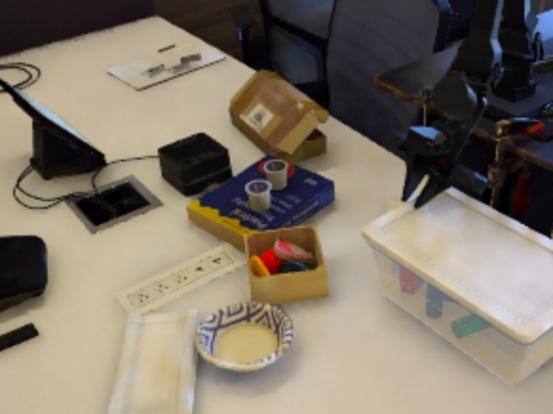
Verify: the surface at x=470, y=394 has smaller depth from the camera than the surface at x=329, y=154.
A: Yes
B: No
A
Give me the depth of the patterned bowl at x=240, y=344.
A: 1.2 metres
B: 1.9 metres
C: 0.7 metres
A
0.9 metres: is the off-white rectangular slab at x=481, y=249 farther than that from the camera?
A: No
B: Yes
B
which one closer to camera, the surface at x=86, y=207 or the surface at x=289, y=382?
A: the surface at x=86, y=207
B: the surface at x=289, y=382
B
